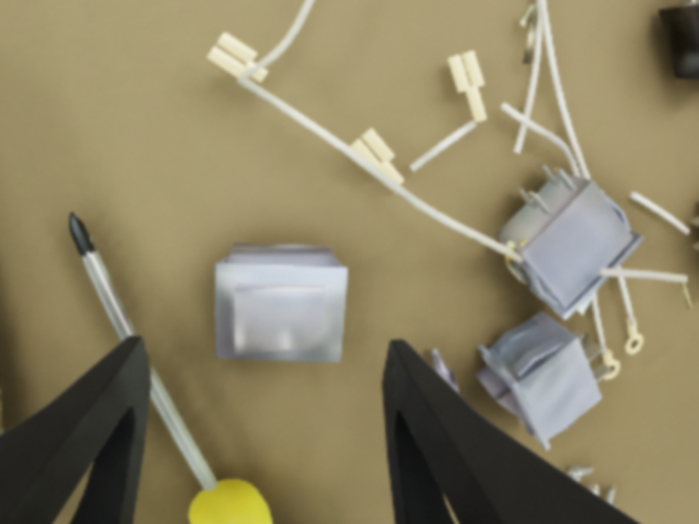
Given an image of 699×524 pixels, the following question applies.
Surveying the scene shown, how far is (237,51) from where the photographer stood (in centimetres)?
11.0

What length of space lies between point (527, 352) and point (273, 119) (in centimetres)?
9.4

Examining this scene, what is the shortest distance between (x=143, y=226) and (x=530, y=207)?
105 mm

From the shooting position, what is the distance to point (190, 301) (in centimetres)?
14.3

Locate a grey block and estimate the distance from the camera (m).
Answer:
[303,310], 0.121 m

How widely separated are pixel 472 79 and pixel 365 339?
77mm

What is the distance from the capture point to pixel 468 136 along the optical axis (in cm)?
13.7

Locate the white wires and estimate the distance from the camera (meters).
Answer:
(222,59), 0.110 meters

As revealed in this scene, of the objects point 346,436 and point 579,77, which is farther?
point 346,436

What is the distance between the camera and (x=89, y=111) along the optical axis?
12.3 centimetres

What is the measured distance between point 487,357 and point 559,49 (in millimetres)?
89

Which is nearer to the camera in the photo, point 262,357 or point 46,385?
point 262,357

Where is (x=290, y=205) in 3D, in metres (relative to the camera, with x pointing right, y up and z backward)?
(-0.015, 0.015, -0.138)

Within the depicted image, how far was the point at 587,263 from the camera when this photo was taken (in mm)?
128

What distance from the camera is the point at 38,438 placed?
0.062 metres

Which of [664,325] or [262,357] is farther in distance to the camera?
[664,325]

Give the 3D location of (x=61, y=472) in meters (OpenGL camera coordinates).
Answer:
(-0.038, -0.030, -0.062)

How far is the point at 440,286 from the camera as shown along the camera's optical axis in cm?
15.0

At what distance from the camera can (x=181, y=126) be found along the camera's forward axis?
0.419 ft
